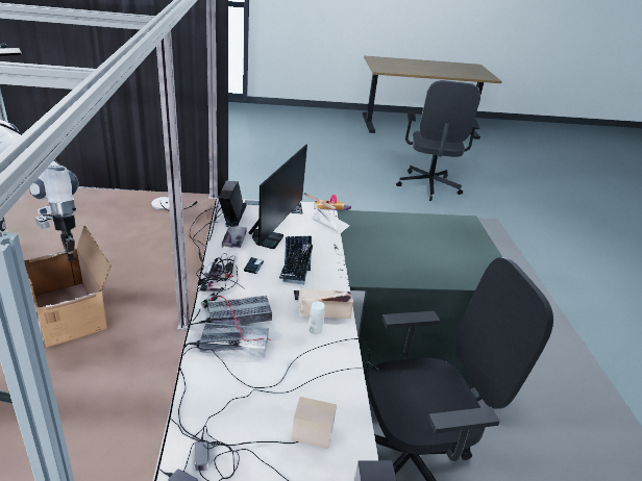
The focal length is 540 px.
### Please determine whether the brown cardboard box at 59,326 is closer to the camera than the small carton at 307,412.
No.

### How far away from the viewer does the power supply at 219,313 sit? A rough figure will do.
2.3 metres.

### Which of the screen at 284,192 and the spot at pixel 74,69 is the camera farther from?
The screen at 284,192.

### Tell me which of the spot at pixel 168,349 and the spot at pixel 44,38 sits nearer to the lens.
The spot at pixel 168,349.

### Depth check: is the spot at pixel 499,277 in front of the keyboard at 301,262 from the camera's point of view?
Yes.

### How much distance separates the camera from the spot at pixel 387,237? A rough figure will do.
3.1 metres.

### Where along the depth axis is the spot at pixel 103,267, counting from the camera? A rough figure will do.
2.1 metres.

